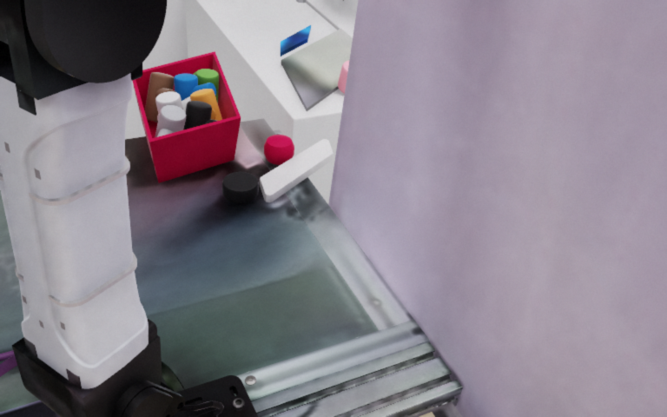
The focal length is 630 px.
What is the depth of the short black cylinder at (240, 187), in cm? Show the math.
True size: about 4.5 cm
Edge pixels: (222, 187), (258, 187)
Size in pixels = 258 - 222 = 36 px
Distance = focal length * true size / size in pixels = 630 * 4.5 / 36 = 78.8 cm
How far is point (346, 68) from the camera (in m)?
1.069
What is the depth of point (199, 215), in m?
0.768
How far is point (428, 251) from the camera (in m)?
0.616
